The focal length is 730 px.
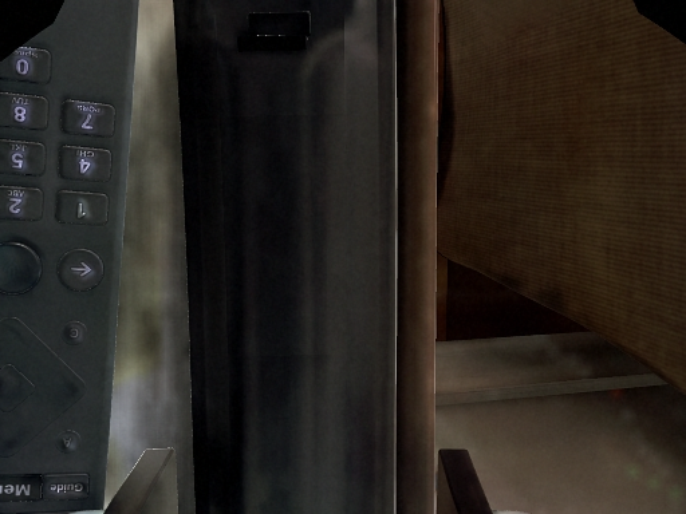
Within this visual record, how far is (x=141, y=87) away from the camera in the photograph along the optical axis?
17.8cm

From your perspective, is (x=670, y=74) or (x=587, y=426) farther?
(x=587, y=426)

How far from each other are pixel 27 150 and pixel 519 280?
1.892ft

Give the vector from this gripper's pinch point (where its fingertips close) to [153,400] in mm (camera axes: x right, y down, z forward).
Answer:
(-40, -17, 5)

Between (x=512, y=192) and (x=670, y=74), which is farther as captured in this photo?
(x=512, y=192)

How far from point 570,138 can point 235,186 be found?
48.6 centimetres

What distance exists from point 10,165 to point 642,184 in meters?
0.458

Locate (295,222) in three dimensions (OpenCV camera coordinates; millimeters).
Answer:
(-10, -7, 156)

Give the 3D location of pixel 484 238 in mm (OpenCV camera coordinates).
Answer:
(144, -18, 740)

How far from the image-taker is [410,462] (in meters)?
0.185

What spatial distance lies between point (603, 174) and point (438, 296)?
413 millimetres

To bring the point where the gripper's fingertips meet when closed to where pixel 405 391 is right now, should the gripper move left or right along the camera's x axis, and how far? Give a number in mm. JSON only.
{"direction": "right", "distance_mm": 25}

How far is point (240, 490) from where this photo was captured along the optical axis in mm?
166

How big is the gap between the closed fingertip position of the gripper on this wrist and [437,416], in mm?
540

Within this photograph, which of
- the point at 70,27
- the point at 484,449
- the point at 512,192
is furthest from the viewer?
the point at 512,192

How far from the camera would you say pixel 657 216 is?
49.9 centimetres

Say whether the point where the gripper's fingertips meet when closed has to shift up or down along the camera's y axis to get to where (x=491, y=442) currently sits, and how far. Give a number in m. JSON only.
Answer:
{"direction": "down", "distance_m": 0.109}

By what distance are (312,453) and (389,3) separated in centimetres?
10.1

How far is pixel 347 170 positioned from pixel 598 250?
0.455m

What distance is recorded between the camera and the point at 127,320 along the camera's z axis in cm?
18.5

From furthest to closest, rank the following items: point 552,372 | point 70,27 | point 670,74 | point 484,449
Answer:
point 552,372, point 484,449, point 670,74, point 70,27

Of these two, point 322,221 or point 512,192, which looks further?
point 512,192

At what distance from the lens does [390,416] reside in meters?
0.172

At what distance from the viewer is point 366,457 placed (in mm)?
170

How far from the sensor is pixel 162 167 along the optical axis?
18.2 centimetres

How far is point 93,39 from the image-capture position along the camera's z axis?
0.488ft

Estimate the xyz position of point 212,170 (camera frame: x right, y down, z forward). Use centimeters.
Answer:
(-2.9, -1.9, 16.0)
